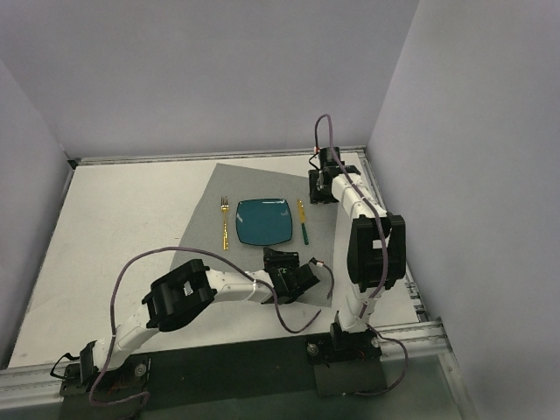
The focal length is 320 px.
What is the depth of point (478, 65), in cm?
70.5
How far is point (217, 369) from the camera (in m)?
0.831
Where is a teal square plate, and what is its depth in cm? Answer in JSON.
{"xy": [262, 229], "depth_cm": 107.6}
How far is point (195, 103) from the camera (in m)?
1.118
